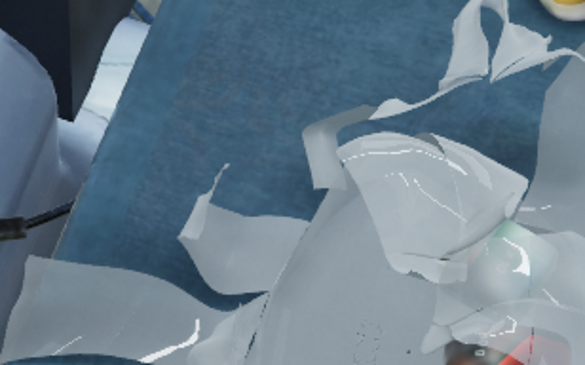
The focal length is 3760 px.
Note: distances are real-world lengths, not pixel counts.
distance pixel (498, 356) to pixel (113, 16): 68 cm
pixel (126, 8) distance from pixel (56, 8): 17 cm
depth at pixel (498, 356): 234 cm
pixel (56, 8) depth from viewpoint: 279 cm
